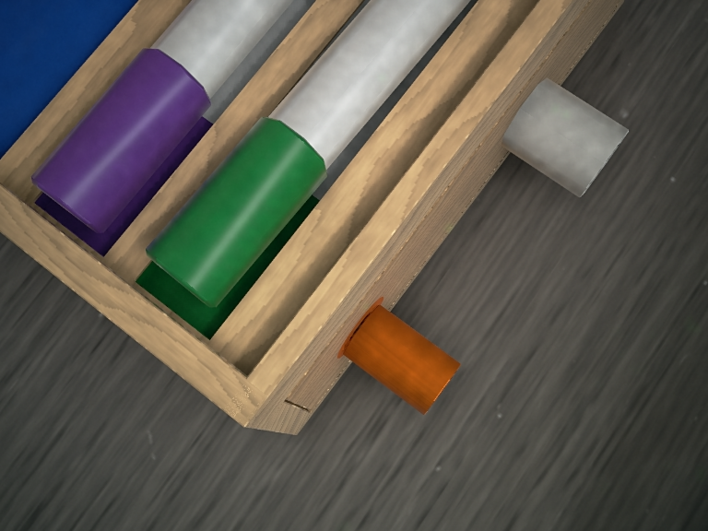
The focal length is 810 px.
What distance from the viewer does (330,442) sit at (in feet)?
0.776

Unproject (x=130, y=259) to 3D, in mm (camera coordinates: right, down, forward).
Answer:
(-49, -1, 179)

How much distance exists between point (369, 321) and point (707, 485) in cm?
10.9

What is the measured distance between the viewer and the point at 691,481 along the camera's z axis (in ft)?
0.747

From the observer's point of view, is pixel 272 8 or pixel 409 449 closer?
pixel 272 8

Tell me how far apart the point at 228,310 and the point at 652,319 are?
0.425 feet

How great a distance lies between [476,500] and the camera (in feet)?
0.756

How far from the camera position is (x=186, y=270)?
0.165m

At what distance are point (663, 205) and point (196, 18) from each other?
0.150 meters

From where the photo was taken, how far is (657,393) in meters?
0.234

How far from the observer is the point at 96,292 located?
170 millimetres

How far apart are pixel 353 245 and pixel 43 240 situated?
0.066m

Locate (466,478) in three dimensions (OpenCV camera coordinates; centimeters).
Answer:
(3.2, 6.1, 23.2)

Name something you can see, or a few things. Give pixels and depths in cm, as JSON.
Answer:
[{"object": "green marker", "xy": [265, 178], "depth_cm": 16.9}, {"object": "rod", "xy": [393, 359], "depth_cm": 20.3}, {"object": "purple-capped marker", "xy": [96, 163], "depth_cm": 17.2}]

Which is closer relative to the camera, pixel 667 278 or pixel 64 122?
pixel 64 122

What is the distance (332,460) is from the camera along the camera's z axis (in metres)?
0.235

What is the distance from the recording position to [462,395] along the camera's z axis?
237 mm
